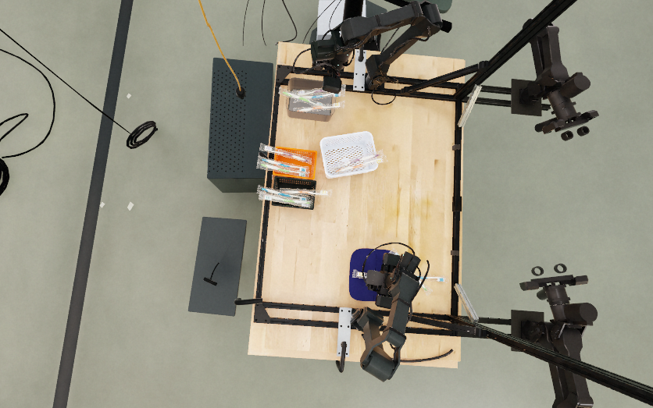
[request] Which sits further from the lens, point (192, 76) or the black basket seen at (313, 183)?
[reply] point (192, 76)
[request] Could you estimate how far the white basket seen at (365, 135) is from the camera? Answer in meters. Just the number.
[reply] 1.32
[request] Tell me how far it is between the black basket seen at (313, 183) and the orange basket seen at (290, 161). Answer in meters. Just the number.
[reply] 0.14
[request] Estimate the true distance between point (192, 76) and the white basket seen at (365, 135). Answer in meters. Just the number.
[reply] 1.37
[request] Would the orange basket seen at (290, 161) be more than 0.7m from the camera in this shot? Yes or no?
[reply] Yes.
